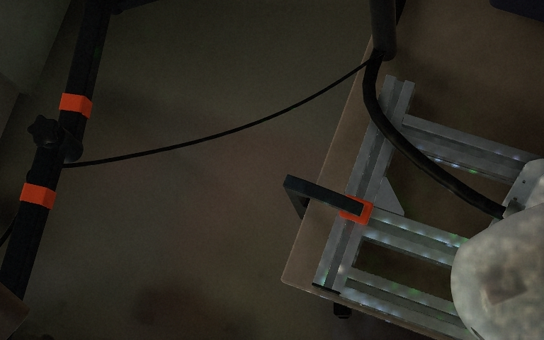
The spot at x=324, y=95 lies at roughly 2.03 metres from the camera.
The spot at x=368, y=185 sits 1.12 metres from the camera.
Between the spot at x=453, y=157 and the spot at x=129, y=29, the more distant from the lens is the spot at x=129, y=29.
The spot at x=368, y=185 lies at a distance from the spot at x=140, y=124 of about 1.05 metres.
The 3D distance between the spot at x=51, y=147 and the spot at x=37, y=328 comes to 1.31 metres.
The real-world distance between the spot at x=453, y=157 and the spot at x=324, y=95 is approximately 0.93 metres.
